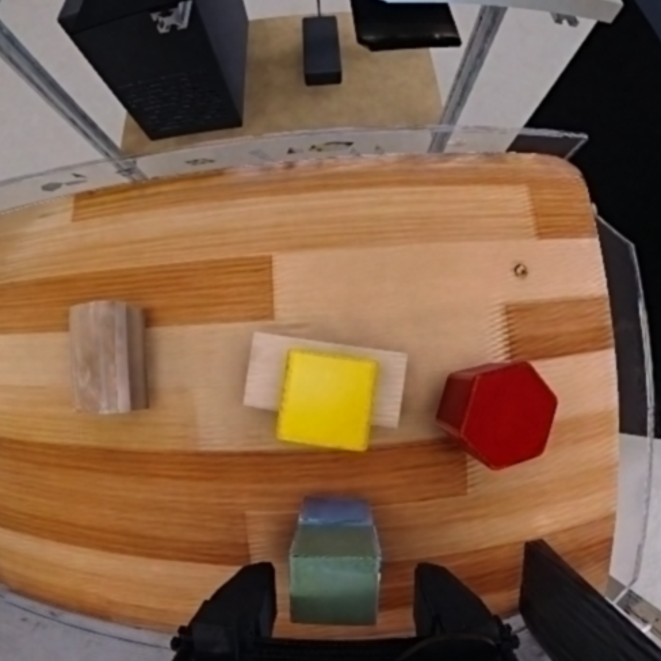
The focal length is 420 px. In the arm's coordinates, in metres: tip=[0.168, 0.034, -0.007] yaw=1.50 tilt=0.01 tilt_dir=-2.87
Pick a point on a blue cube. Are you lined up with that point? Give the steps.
Blue cube: pixel (355, 514)
Where the gripper would land: (344, 575)
Error right in the picture ≈ 0.004 m
Error up in the picture ≈ 0.025 m
Picture right, in the arm's axes = (cos(yaw), sin(yaw)) = (cos(1.50), sin(1.50)) = (0.071, 0.997)
Picture up, in the arm's axes = (-sin(yaw), cos(yaw)) = (-0.997, 0.071)
Move = error right × picture right + error up × picture up = 0.004 × (0.071, 0.997) + 0.025 × (-0.997, 0.071) = (-0.025, 0.006) m
Goal = tip + move = (0.168, 0.034) + (-0.025, 0.006) = (0.143, 0.040) m
Distance to move = √((-0.025)² + 0.006²) = 0.026 m
Lined up (within 0.02 m)? 0.026 ≥ 0.02, so no
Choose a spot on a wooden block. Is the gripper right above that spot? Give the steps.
Wooden block: pixel (119, 342)
Where the gripper would land: (344, 575)
Error right in the picture ≈ -0.097 m
Error up in the picture ≈ 0.093 m
Picture right, in the arm's axes = (cos(yaw), sin(yaw)) = (cos(1.50), sin(1.50)) = (0.071, 0.997)
Picture up, in the arm's axes = (-sin(yaw), cos(yaw)) = (-0.997, 0.071)
Move = error right × picture right + error up × picture up = -0.097 × (0.071, 0.997) + 0.093 × (-0.997, 0.071) = (-0.100, -0.090) m
Goal = tip + move = (0.168, 0.034) + (-0.100, -0.090) = (0.068, -0.056) m
Distance to move = √((-0.100)² + (-0.090)²) = 0.135 m
Lined up (within 0.02 m)? 0.135 ≥ 0.02, so no
